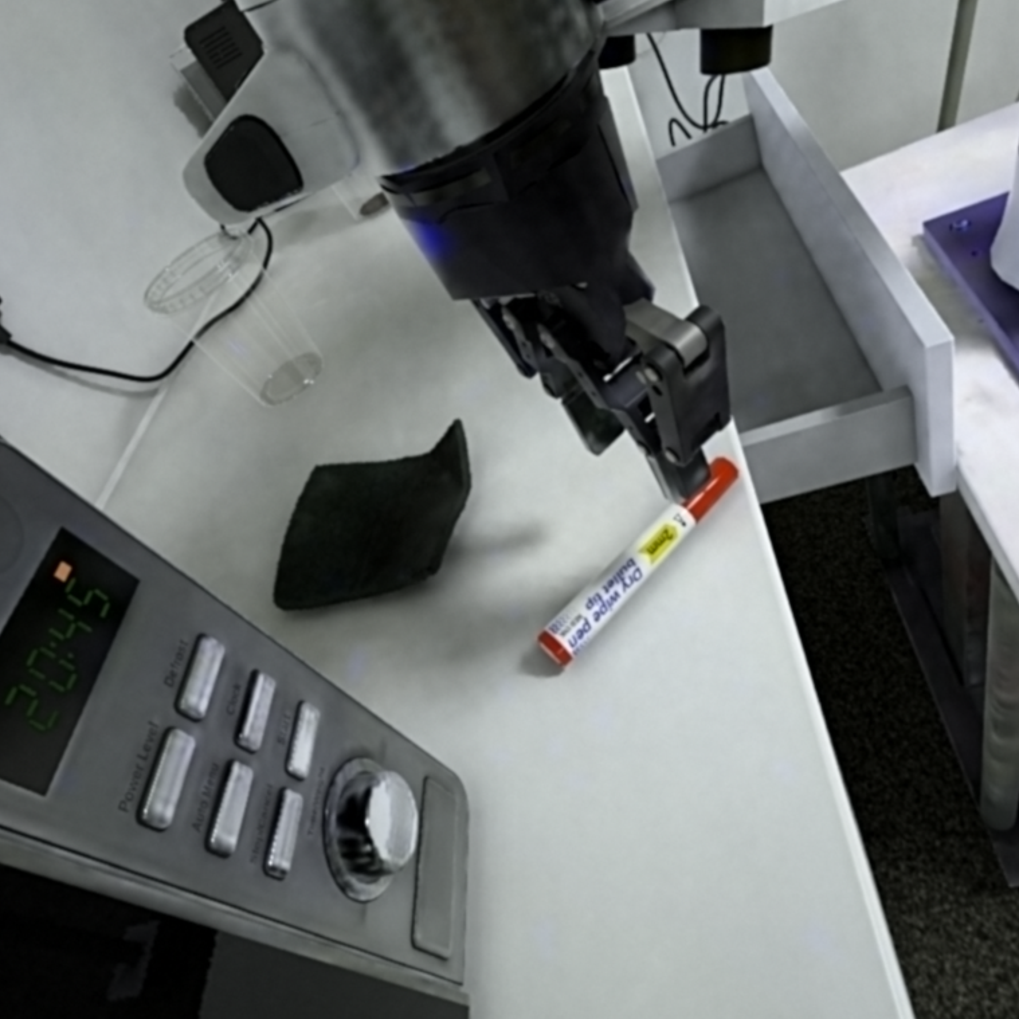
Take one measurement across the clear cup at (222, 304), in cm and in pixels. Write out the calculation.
Real size ≈ 15.7 cm
Edge pixels: (183, 252), (292, 398)
Size in pixels = √((292 − 183)² + (398 − 252)²) = 182 px
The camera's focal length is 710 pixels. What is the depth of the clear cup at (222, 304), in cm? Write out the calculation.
Depth = focal length × real size ÷ size in pixels = 710 × 15.7 ÷ 182 = 61.2 cm
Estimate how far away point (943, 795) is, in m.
1.01
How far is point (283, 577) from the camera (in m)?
0.46
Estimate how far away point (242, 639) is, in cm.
21.3
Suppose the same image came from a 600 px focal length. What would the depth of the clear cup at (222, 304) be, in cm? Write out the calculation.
Depth = focal length × real size ÷ size in pixels = 600 × 15.7 ÷ 182 = 51.8 cm
